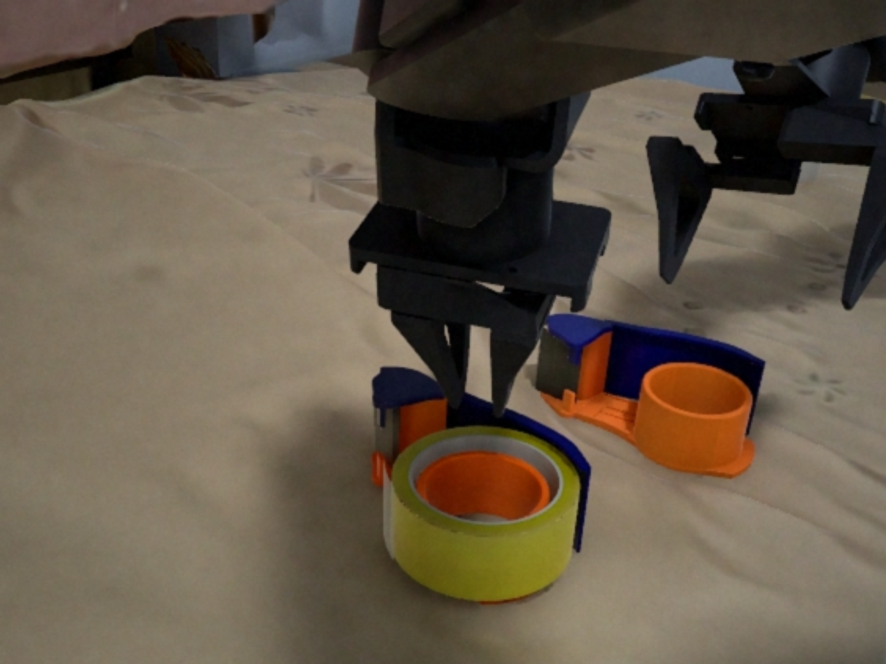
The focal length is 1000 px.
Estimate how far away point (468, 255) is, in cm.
40.5
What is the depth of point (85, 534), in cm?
52.6
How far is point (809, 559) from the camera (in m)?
0.56
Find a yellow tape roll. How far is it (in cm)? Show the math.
Pixel: (527, 564)
Endpoints: (394, 513), (576, 513)
Size in the image = 576 - 394 = 182 px
Physical size ≈ 9.1 cm
Distance = focal length × physical size / size in the image = 1000 × 9.1 / 182 = 50.0 cm
